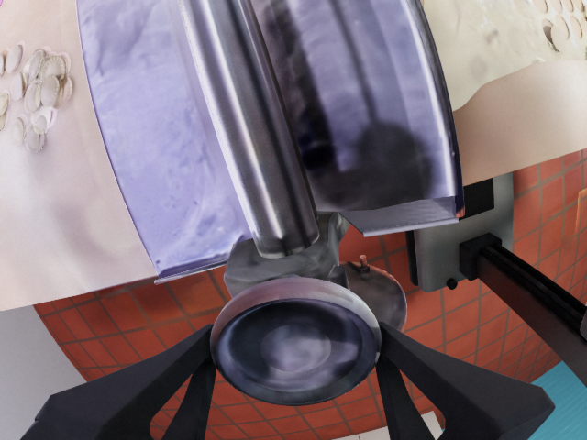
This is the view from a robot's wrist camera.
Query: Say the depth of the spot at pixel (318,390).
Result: 105 mm
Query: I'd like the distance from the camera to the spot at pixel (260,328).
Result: 95 mm
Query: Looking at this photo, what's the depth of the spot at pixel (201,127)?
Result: 192 mm
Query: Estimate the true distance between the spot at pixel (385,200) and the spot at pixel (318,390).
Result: 137 mm
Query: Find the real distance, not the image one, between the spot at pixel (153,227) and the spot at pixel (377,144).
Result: 192 mm
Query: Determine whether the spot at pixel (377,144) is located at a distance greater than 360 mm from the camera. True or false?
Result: false
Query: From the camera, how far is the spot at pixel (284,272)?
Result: 150 mm
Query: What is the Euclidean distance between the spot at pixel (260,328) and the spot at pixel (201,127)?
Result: 158 mm
